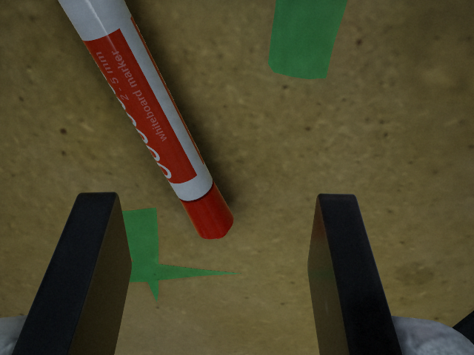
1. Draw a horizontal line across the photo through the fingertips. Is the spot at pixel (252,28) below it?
No.
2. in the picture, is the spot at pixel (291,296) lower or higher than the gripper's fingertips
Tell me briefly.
In the picture, the spot at pixel (291,296) appears lower than the gripper's fingertips.
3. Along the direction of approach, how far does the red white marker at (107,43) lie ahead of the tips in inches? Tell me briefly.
Roughly 2.8 inches ahead of the tips.
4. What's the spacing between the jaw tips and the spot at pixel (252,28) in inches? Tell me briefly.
The gap is 3.5 inches.
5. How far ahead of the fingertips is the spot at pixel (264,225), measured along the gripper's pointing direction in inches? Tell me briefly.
Something like 3.8 inches.
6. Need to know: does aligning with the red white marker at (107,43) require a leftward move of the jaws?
yes
